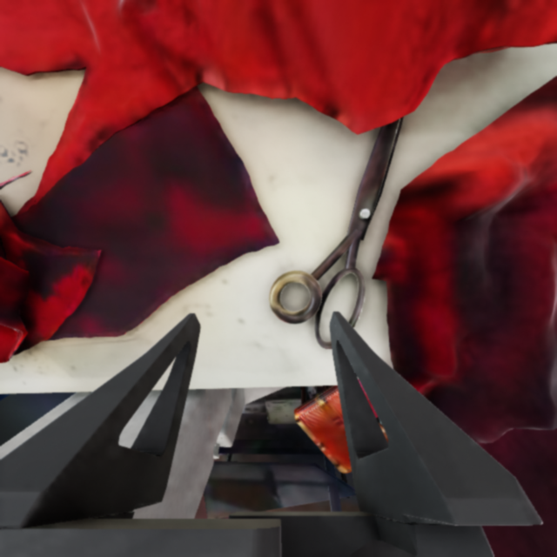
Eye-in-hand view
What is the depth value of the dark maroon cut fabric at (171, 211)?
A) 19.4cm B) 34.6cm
A
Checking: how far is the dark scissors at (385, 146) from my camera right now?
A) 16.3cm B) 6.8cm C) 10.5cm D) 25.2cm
A
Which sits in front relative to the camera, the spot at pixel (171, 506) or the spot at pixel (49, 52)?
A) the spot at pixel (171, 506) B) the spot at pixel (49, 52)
B
